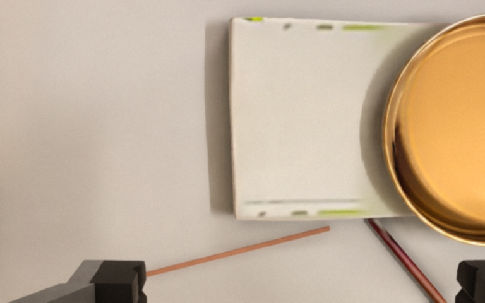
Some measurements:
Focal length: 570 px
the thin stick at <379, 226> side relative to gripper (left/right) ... right
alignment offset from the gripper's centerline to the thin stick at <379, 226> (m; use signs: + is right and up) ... 0.08, -0.06
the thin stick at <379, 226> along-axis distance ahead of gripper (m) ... 0.24
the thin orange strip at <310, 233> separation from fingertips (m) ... 0.25
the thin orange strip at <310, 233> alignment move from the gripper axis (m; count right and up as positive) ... 0.03, -0.07
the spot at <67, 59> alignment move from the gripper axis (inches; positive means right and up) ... -5, 2
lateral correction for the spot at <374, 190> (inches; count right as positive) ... 3
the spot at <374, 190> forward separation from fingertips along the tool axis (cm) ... 22
